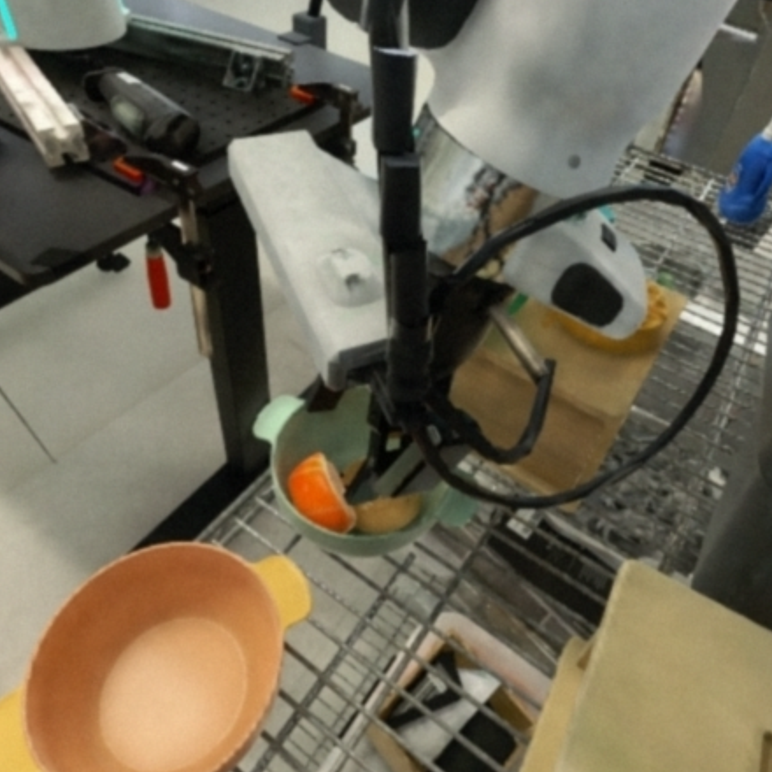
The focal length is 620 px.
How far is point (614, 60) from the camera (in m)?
0.21
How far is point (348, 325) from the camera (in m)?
0.21
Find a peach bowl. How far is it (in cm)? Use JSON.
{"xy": [186, 650], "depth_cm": 34.9}
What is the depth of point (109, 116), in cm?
71.3
